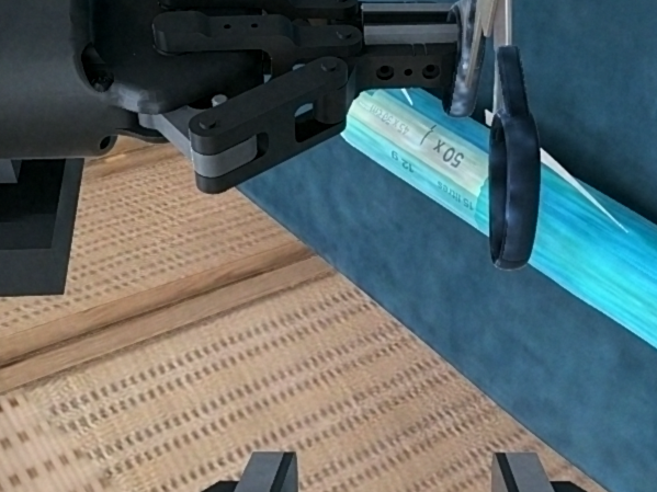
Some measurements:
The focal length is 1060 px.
[request] Quick one: depth of the scissors at column 524, row 149? Answer in m. Answer in JSON.
[reply] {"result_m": 0.3}
[request] From where this photo was taken, how far away is point column 435, row 481? Answer in m. Answer in JSON.
[reply] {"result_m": 1.2}
[request] Checking: how far is point column 226, row 264 from my camera right now? Answer in m. Answer in JSON.
[reply] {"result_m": 1.4}
